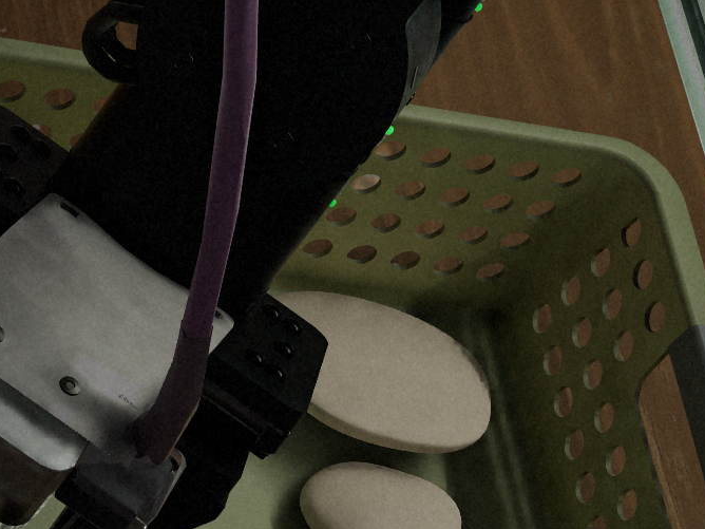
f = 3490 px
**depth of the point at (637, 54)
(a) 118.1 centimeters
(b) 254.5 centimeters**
a

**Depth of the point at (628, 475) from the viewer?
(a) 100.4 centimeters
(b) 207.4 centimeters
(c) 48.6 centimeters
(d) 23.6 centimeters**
a

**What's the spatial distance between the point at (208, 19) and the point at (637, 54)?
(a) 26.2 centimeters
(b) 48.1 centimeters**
b

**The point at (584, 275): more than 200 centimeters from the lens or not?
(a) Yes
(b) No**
b

